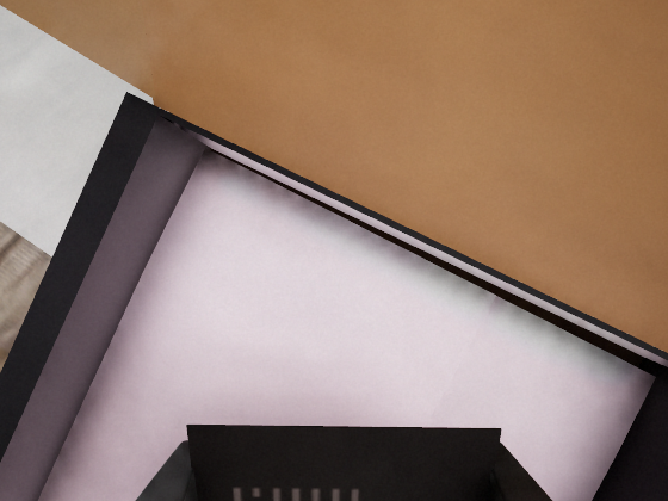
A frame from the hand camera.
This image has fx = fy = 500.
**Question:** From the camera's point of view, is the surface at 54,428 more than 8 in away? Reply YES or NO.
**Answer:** NO

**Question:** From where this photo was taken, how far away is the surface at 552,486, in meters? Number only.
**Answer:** 0.146

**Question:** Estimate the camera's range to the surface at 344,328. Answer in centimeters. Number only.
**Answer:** 14.0

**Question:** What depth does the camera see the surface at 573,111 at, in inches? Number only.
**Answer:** 2.6

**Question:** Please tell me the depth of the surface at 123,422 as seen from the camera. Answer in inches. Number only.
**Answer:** 5.6

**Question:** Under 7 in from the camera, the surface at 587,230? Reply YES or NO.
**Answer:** YES

